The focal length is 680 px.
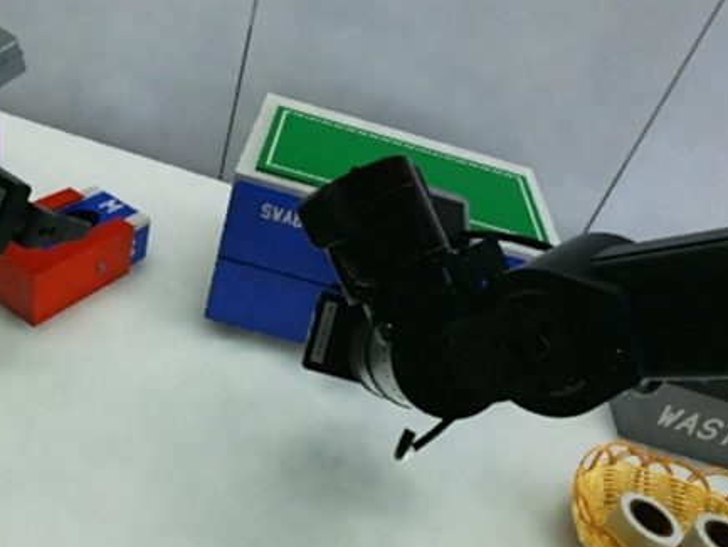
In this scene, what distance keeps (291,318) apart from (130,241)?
0.505 ft

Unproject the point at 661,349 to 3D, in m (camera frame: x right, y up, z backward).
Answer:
(0.101, -0.026, -0.239)

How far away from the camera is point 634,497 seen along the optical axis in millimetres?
502

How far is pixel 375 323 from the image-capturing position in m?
0.356

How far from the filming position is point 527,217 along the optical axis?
562mm

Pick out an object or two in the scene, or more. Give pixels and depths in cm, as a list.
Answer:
- glove box (101,212): 56.6 cm
- tape roll (703,539): 48.8 cm

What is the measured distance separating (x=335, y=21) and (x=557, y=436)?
0.436 m

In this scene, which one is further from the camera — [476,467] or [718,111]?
[718,111]

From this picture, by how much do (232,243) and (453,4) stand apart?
32.1 cm

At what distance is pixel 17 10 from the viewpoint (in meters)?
0.681

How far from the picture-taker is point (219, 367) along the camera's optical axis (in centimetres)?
53.1

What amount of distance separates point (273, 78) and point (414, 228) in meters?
0.440

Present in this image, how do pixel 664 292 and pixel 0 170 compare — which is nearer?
pixel 664 292

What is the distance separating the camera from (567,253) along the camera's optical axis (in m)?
0.268

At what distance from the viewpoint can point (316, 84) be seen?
69.8 centimetres

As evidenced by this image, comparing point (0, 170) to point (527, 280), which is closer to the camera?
point (527, 280)

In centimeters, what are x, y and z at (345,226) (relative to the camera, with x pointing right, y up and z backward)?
(-0.9, 2.1, -30.8)

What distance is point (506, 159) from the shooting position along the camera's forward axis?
2.373 ft
